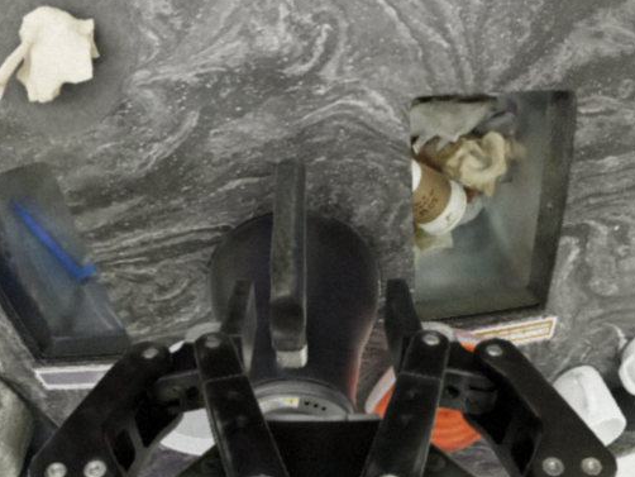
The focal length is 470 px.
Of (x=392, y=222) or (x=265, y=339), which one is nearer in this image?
(x=265, y=339)

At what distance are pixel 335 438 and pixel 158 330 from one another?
39.4 cm

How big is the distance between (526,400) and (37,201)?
67.2 cm

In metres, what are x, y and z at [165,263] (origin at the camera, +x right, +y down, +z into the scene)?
(-0.139, 0.022, 0.413)

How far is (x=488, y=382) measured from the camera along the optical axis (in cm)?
12.7

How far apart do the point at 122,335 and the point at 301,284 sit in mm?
356

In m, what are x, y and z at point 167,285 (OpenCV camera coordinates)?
(-0.141, 0.043, 0.427)

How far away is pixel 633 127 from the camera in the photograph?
0.349m

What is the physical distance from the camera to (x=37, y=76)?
0.911ft

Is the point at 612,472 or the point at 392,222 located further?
the point at 392,222

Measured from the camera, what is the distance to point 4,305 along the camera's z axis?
44.3cm

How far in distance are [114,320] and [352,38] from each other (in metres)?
0.515

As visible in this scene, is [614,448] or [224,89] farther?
[614,448]

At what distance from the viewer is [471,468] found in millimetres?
505

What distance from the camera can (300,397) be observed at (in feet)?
0.875

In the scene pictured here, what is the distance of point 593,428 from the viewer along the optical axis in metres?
0.502

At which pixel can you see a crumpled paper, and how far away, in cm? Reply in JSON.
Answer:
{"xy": [48, 38], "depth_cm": 27.1}

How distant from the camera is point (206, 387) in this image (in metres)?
0.111
